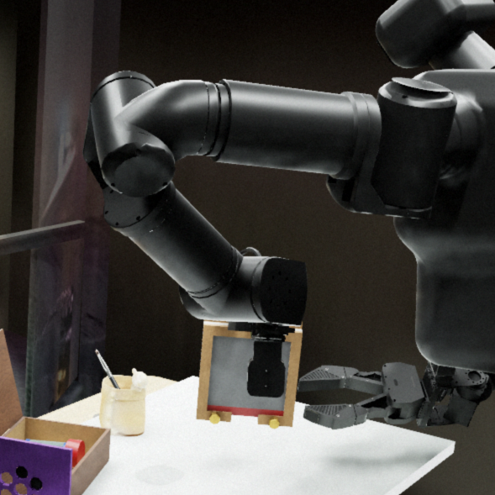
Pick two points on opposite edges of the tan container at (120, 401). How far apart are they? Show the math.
Physical span ≈ 6.9 cm
Edge pixels: (100, 400), (145, 403)
Apparent span = sqrt((145 - 100)^2 + (403 - 400)^2) = 45 px
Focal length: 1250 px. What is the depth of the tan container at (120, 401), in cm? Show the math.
Depth = focal length * physical span / apparent span = 1250 * 6.9 / 45 = 191.7 cm
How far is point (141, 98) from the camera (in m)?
1.278
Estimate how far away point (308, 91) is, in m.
1.316
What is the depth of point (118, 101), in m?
1.296
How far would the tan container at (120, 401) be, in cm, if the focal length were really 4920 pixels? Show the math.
Depth = focal length * physical span / apparent span = 4920 * 6.9 / 45 = 754.4 cm
